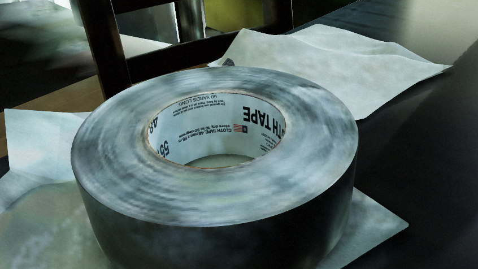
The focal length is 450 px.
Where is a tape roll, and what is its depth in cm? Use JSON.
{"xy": [203, 213], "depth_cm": 19.1}
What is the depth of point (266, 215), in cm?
18.9
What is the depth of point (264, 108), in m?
0.27
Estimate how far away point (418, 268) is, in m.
0.23
